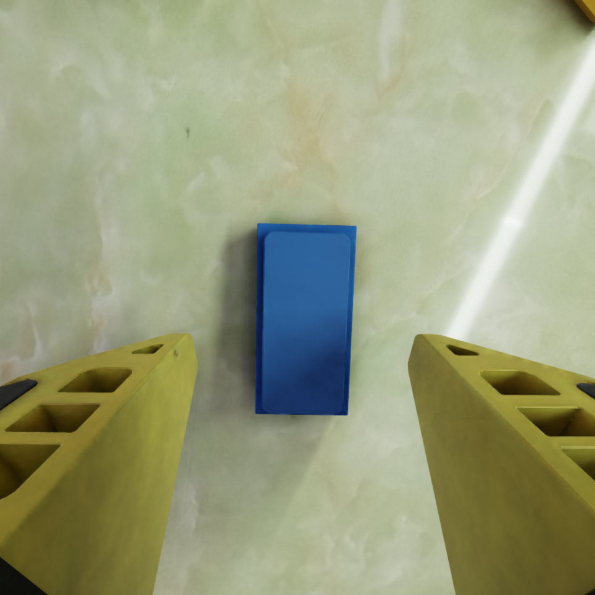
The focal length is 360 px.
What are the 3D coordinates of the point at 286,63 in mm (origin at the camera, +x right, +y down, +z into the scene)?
(-4, -81, 125)

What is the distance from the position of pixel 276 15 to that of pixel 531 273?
0.131 meters

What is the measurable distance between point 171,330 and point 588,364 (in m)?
0.164

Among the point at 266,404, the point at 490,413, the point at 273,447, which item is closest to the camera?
the point at 490,413

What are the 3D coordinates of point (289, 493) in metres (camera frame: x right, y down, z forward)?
(-0.003, 0.080, 0.150)

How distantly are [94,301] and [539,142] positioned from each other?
0.569 feet

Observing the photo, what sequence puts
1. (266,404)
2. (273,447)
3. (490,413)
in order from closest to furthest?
(490,413)
(266,404)
(273,447)

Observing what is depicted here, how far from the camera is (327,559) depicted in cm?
15.5

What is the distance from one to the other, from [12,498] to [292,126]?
124mm

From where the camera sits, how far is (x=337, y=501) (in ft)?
0.496

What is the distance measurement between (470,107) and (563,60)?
0.036 metres

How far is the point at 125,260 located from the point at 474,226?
0.130m

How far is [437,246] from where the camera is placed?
0.447 ft

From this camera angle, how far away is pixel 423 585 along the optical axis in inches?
6.23

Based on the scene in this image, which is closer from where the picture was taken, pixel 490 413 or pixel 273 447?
pixel 490 413

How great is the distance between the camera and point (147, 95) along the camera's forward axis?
126 mm

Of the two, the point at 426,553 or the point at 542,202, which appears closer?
the point at 542,202

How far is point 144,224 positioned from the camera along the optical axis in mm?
132

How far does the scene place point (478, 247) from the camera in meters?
0.137

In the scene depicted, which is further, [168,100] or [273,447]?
[273,447]

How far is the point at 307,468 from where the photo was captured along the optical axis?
0.149 meters

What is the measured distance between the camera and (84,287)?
0.444ft

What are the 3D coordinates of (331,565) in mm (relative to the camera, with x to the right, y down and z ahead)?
(14, 113, 156)
